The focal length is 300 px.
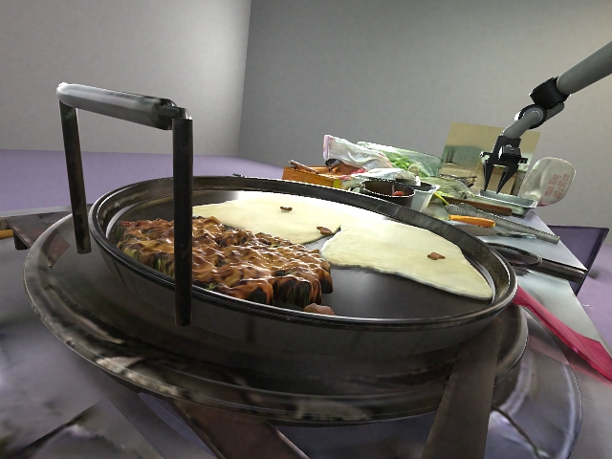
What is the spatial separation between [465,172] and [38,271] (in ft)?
5.958

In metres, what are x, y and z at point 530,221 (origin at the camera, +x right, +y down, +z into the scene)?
(0.865, -0.031, 1.158)

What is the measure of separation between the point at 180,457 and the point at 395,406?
14.9 cm

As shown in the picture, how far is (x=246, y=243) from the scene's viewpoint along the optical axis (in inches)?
13.93

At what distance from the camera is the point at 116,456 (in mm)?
192

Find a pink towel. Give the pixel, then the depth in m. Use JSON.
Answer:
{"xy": [594, 350], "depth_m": 0.396}

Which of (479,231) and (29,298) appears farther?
(479,231)

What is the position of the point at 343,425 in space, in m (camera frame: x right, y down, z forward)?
(0.029, 0.150, 0.230)

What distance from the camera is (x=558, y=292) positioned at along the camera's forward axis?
594 millimetres

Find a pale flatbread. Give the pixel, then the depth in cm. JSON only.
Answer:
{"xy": [411, 254], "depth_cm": 44.6}

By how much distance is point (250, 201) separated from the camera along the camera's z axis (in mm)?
607

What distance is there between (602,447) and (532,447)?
0.081 metres

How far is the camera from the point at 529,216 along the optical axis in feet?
4.176

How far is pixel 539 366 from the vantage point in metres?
0.342

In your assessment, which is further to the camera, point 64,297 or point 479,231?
point 479,231

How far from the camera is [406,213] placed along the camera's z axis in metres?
0.667

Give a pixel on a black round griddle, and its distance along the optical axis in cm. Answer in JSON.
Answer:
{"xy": [406, 316], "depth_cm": 29.4}

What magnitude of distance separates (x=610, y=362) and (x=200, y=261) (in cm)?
51.3

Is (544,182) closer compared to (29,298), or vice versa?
(29,298)

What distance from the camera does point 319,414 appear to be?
0.192 metres
